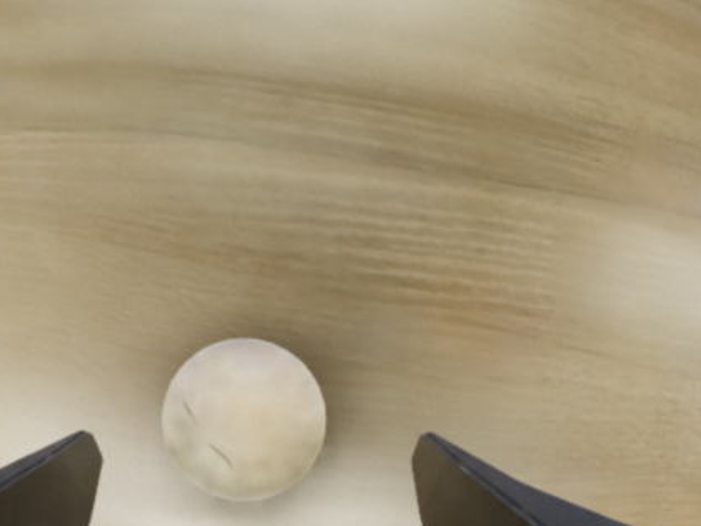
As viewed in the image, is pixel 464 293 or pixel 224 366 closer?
pixel 224 366

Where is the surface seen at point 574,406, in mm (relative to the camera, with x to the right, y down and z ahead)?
(75, 45, 166)

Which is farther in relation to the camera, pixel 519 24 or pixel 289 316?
pixel 519 24

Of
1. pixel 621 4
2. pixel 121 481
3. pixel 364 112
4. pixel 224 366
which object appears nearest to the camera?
pixel 224 366

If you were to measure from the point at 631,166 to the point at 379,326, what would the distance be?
11.1 cm

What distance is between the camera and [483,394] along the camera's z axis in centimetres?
16.2

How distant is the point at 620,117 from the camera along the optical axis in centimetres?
18.1

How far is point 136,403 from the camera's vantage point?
147 millimetres

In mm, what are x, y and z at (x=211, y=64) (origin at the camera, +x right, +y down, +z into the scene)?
(-43, -64, 163)

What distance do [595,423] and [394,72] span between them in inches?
5.21

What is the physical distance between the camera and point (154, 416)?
0.484 ft

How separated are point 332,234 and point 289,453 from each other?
0.07 m

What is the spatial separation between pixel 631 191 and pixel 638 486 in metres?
0.10

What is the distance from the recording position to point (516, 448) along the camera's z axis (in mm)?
161

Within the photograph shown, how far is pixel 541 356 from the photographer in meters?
0.17

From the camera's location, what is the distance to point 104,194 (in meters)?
0.15

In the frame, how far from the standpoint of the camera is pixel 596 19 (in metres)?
0.19
